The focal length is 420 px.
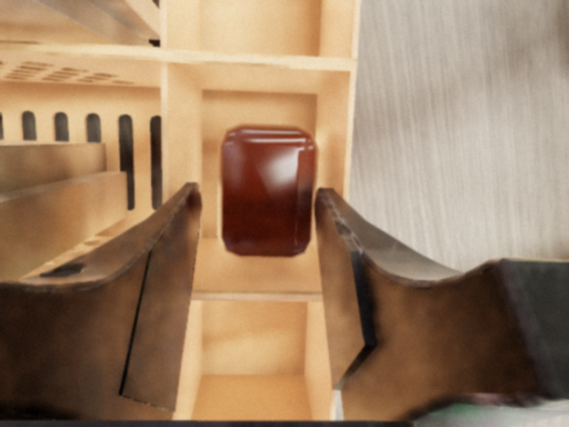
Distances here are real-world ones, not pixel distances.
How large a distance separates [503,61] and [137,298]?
0.749 feet

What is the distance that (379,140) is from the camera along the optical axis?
0.758ft

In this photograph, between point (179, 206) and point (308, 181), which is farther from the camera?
point (308, 181)

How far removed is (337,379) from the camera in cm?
11.6

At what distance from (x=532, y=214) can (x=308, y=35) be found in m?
0.163

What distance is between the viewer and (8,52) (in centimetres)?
12.8

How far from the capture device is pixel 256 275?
0.553 ft

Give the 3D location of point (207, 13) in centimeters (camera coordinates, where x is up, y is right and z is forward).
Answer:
(9.8, -3.8, 20.7)

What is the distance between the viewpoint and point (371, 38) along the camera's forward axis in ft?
0.727

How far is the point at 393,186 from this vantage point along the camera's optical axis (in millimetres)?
236

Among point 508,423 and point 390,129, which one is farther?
point 390,129

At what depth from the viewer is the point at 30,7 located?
0.105 meters

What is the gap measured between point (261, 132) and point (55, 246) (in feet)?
0.266

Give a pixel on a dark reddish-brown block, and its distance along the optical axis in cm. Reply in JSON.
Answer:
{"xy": [281, 205], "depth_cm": 15.5}

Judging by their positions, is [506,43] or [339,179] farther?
[506,43]

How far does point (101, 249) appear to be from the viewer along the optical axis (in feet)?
0.294

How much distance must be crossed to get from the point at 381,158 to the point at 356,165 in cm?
1.5

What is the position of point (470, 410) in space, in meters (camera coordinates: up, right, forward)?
(-0.026, 0.024, 0.055)
